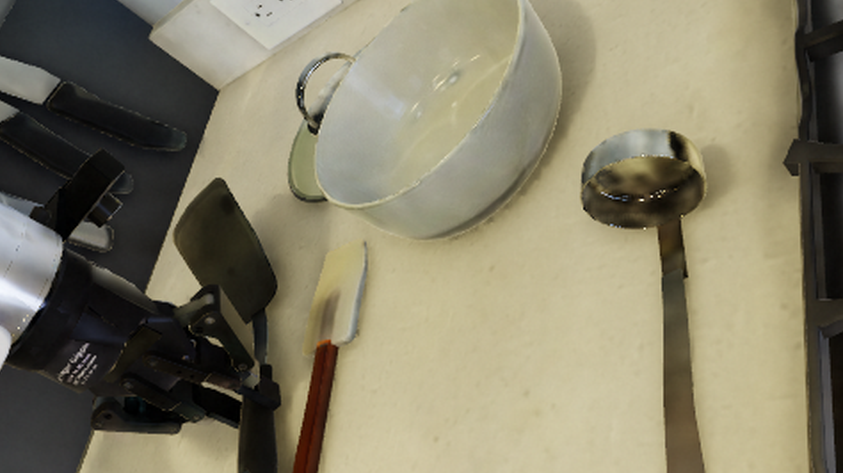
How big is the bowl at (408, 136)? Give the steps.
Physical span ≈ 16.1 cm
Edges: (364, 221), (529, 2)
Apparent span = √((529 − 364)² + (221 − 2)²) = 274 px
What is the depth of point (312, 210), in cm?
66.4
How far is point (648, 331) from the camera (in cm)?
37.7
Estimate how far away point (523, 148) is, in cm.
45.9
